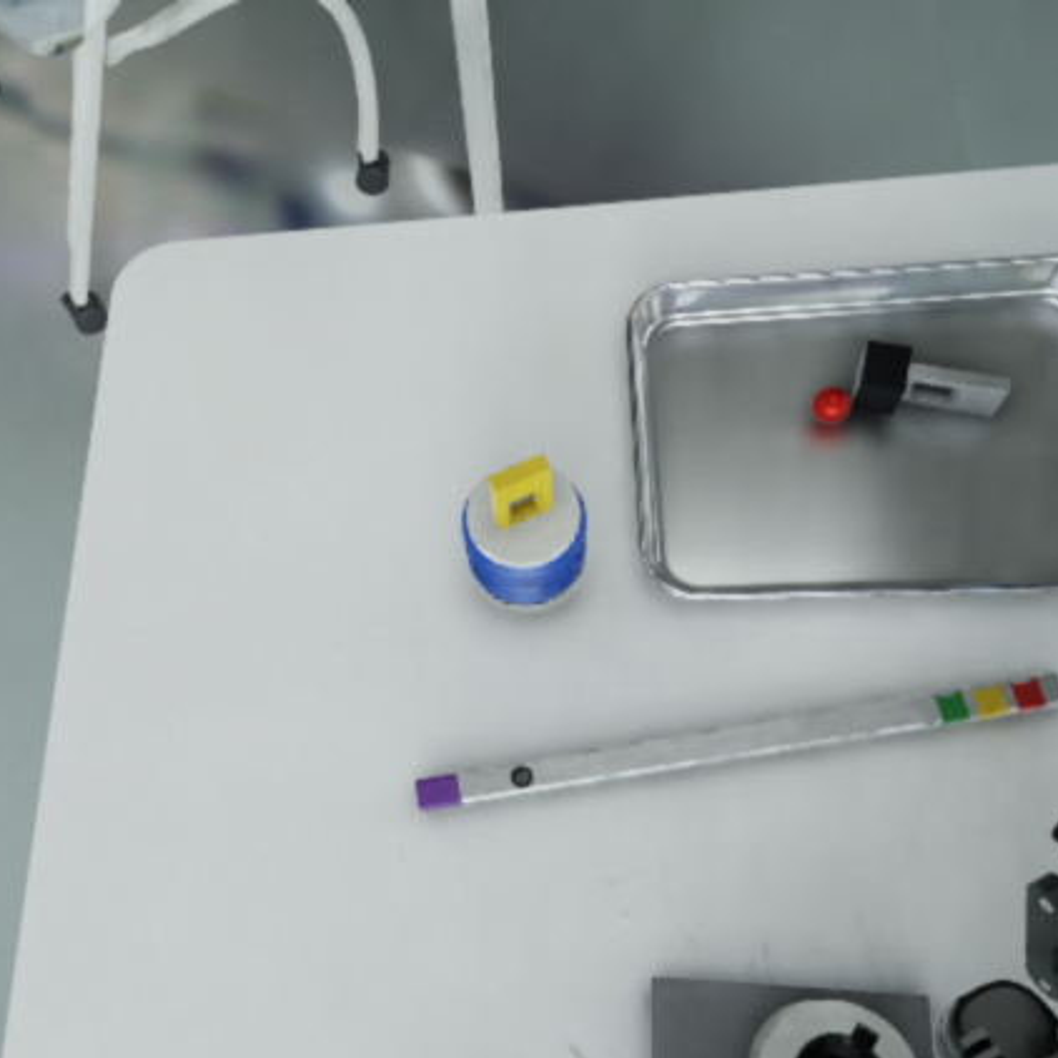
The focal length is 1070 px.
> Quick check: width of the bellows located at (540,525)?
5.5 centimeters
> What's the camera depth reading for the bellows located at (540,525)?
46.9 centimeters
